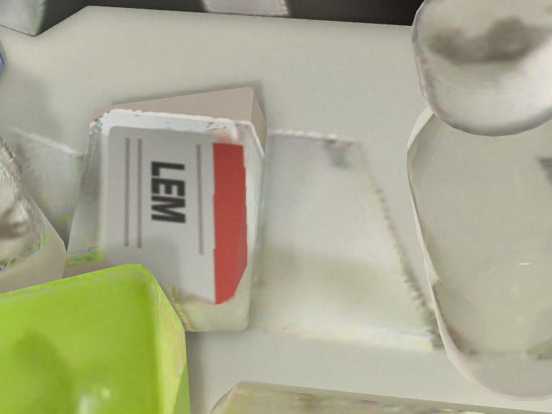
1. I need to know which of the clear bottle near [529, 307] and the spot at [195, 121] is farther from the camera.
spot at [195, 121]
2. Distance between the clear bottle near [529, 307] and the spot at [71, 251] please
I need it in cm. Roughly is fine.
14
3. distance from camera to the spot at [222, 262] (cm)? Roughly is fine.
33
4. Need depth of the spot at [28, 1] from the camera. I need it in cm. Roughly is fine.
40
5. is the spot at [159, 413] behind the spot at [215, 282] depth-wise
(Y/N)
N.
